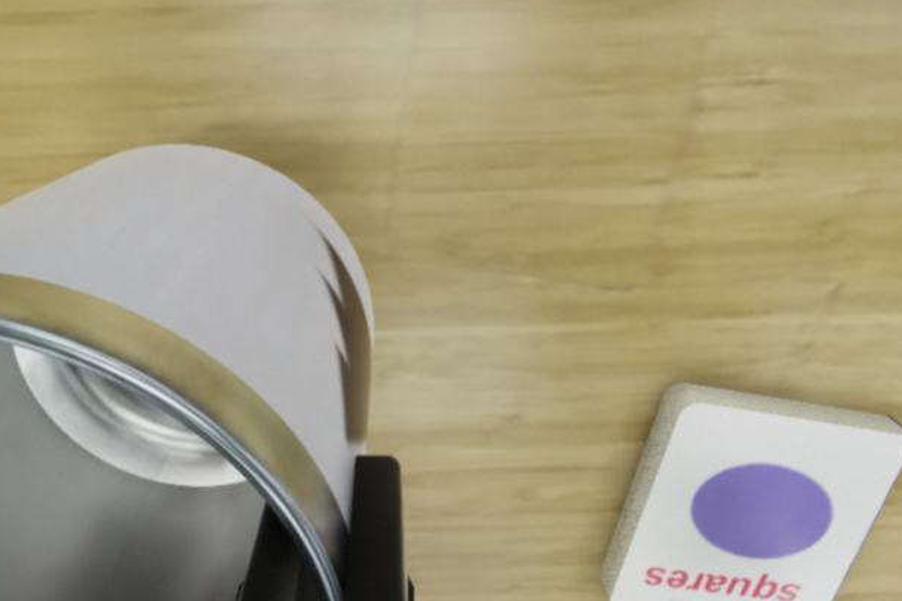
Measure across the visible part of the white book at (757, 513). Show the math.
True size ≈ 9.1 cm
Edge pixels: (629, 493), (869, 532)
Size in pixels = √((869 − 629)² + (532 − 493)²) = 243 px
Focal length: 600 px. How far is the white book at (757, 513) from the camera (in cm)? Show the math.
Distance = focal length × true size / size in pixels = 600 × 9.1 / 243 = 22.5 cm
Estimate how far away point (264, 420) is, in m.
0.067
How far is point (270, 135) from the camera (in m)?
0.200
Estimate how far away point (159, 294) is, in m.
0.072
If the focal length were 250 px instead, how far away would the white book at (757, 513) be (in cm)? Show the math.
Distance = focal length × true size / size in pixels = 250 × 9.1 / 243 = 9.4 cm
